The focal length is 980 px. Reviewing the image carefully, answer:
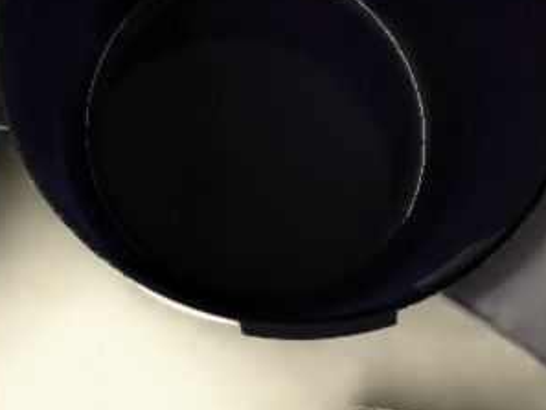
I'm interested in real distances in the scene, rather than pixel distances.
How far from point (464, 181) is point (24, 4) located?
11.4 centimetres

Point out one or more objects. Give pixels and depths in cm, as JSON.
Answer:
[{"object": "black pot", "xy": [440, 4], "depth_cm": 25.3}]

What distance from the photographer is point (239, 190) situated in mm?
265

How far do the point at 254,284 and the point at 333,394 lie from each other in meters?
0.036

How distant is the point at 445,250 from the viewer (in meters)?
0.221

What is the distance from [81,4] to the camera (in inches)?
9.64

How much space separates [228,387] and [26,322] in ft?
0.185

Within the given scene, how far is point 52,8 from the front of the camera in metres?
0.224

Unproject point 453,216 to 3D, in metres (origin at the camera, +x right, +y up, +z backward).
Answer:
(0.043, -0.003, -0.242)

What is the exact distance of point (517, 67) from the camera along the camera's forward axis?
224mm

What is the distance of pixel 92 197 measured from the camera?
0.847ft

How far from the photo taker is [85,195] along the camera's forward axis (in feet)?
0.842

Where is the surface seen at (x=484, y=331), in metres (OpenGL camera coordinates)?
(0.056, -0.034, -0.268)

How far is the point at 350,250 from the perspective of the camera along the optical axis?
0.265 meters
